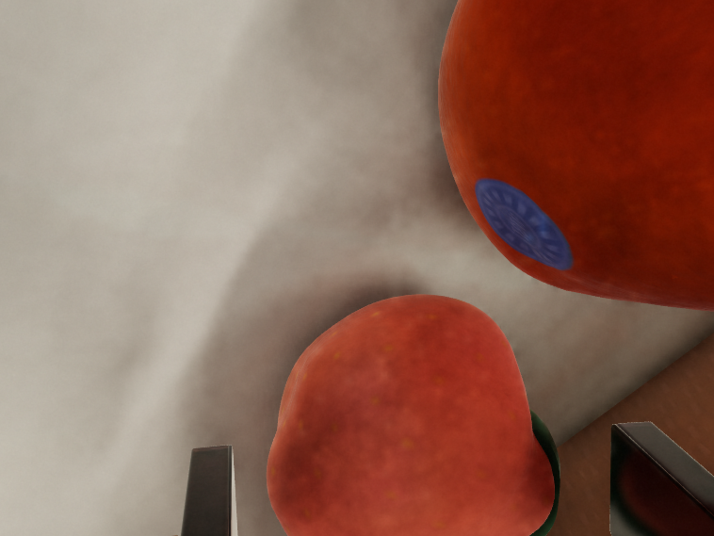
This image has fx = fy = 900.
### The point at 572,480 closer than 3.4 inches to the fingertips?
Yep

